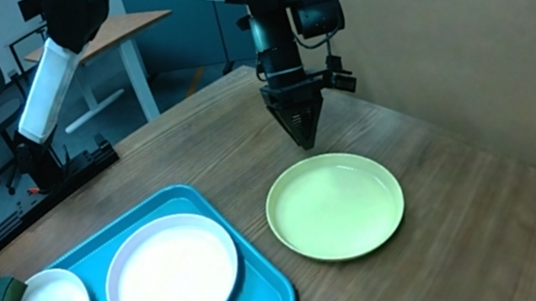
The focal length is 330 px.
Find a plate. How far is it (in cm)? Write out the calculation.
Position in the image: (337, 202)
Edge pixels: (266, 207), (403, 207)
Apparent size = 403 − 266 = 137 px
Physical size ≈ 18.5 cm
Distance = focal length × physical size / apparent size = 330 × 18.5 / 137 = 44.6 cm
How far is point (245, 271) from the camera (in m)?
0.381
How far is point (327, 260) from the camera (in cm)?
36.2
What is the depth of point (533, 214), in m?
0.365
